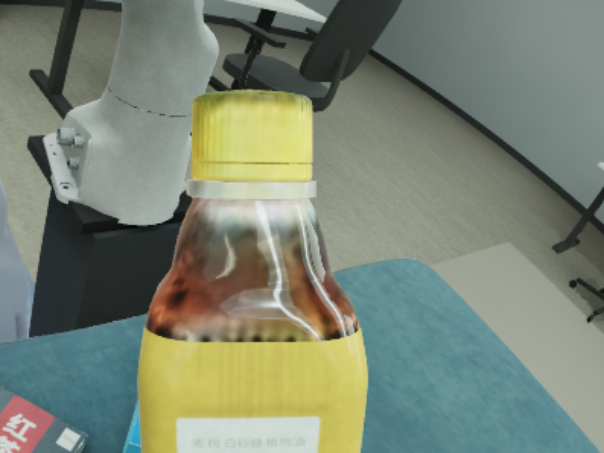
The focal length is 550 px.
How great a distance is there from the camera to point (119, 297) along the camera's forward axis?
2.282 ft

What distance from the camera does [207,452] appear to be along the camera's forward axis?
0.392 ft

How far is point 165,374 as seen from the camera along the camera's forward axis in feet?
0.38

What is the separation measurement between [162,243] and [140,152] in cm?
14.0

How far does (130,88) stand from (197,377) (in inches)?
19.76

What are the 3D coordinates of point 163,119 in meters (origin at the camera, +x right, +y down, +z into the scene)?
(-0.147, -0.118, 0.580)

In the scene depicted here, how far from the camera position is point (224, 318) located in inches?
4.71

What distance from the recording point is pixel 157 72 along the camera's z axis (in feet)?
1.79

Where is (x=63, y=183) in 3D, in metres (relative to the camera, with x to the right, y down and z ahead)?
(-0.288, -0.058, 0.628)

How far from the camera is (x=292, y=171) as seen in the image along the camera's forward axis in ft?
0.43

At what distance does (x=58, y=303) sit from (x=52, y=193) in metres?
0.15

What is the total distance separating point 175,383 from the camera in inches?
4.60

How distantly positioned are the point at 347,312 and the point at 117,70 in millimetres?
513

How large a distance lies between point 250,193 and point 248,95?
0.02 meters

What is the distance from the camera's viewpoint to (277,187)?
0.13 m

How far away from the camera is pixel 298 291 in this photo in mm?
126

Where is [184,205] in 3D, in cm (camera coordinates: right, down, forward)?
(-15.0, -2.7, 70.0)
